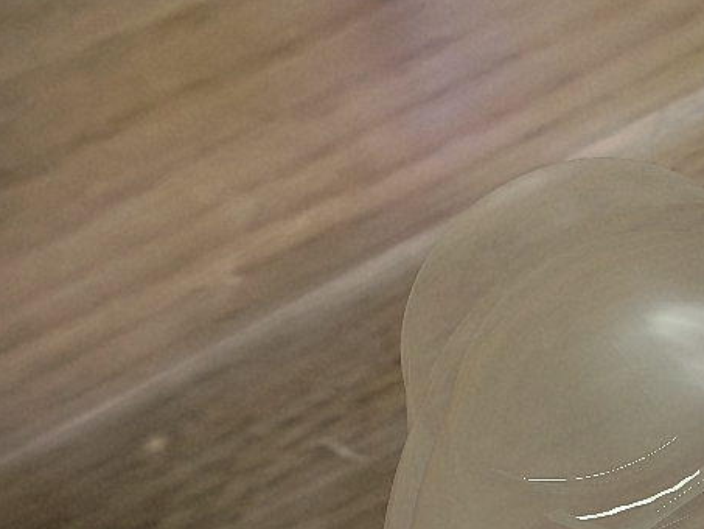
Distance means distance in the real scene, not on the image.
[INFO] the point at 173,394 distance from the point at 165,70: 0.05 m.
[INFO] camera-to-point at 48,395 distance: 0.19 m.
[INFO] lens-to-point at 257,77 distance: 0.17 m.
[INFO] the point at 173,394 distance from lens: 0.19 m.
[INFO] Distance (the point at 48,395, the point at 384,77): 0.07 m.
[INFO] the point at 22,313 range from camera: 0.18 m.
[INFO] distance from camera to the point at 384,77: 0.17 m.
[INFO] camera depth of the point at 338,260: 0.18 m.
